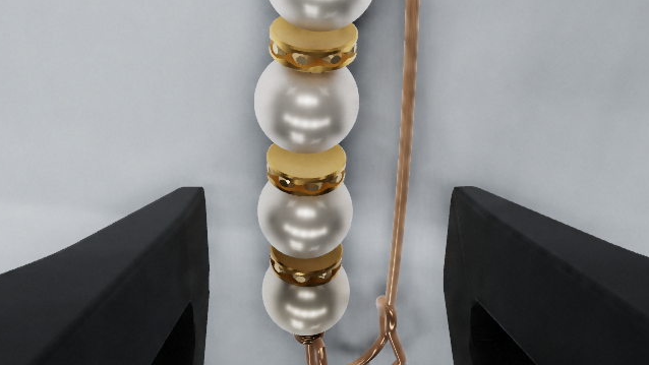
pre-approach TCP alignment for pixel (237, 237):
0.4 in to the left and 0.2 in down
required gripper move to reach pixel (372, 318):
0.3 in to the right, 0.8 in down and 0.4 in forward
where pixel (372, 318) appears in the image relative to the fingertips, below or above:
below
